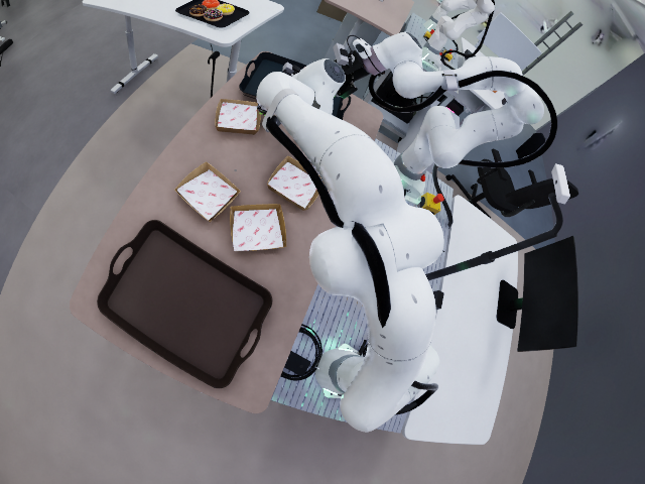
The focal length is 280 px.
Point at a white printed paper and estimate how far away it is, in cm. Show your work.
Position in the image: (260, 236)
Endpoints: (232, 231), (279, 228)
Size in the image = sqrt((279 - 232)^2 + (231 - 228)^2) = 47 px
True size ≈ 13.1 cm
Depth = focal length * true size / size in the image = 280 * 13.1 / 47 = 78.0 cm
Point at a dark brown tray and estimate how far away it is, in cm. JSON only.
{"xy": [165, 274], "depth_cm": 65.0}
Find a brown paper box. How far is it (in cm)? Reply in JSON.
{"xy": [236, 101], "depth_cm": 84.9}
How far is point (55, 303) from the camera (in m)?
1.123
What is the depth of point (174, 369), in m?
0.592
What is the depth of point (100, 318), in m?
0.554
